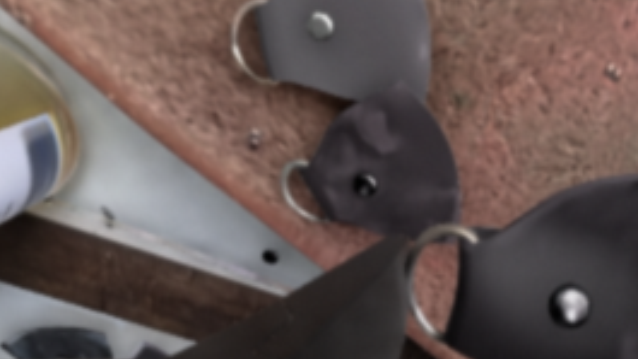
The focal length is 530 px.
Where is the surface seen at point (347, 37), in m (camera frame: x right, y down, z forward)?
(0.012, -0.044, 0.176)

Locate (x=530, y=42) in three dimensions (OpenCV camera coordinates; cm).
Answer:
(6.7, -4.4, 16.0)

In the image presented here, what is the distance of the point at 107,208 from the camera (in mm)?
318

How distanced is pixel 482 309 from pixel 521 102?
98 mm

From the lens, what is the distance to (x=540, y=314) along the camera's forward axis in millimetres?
90

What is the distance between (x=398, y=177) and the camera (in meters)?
0.187

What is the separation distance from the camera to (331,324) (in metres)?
0.071

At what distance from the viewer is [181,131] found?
0.211 metres

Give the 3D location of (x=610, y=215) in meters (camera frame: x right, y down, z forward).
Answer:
(0.053, 0.006, 0.086)

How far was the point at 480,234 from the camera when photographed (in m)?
0.094

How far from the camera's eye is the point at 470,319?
93 millimetres

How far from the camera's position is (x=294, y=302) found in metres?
0.079

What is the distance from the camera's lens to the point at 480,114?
173mm
